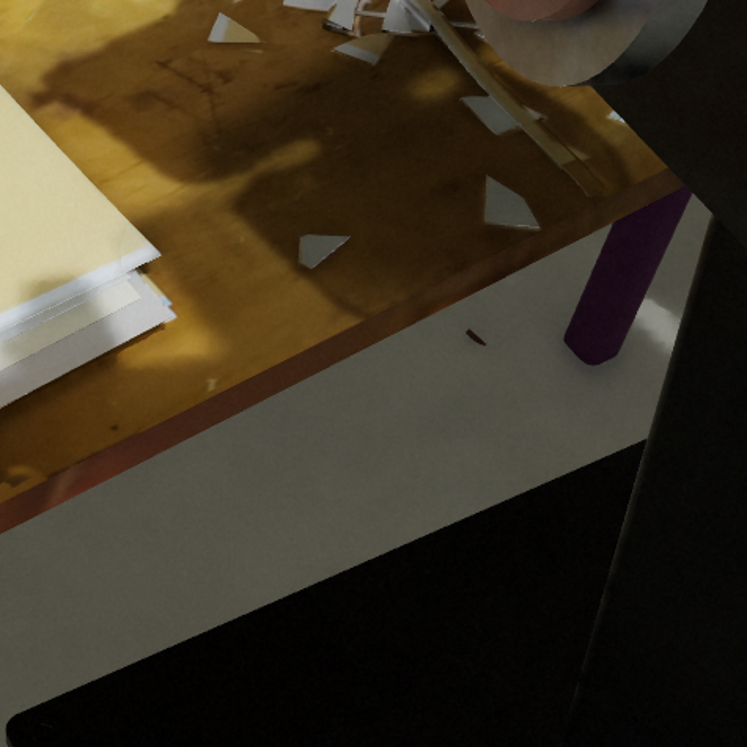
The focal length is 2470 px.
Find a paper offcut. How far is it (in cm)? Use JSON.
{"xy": [502, 118], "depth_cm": 114.1}
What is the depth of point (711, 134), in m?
0.829
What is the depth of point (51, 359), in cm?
101.9
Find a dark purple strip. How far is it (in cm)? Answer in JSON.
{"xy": [614, 279], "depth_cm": 196.8}
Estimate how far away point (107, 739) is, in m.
1.403
